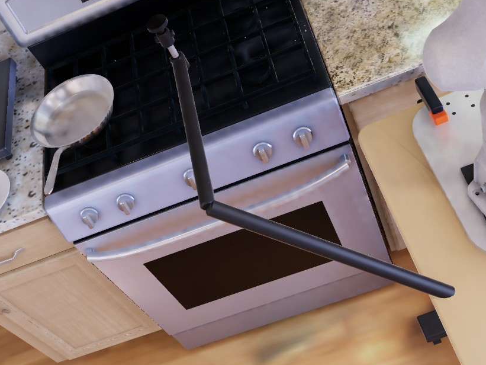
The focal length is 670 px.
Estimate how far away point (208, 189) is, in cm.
107.3
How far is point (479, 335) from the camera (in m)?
1.122
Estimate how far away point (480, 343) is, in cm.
111.4
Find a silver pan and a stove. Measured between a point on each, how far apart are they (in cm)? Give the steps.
Silver pan: at (87, 101), depth ~ 176.6 cm
Stove: at (261, 67), depth ~ 163.6 cm
Offset across the image ~ 45.5 cm
Depth offset = 176.6 - 163.6 = 13.0 cm
Straight-line distance = sqrt(offset across the image**2 + depth offset**2) = sqrt(45.5**2 + 13.0**2) = 47.3 cm
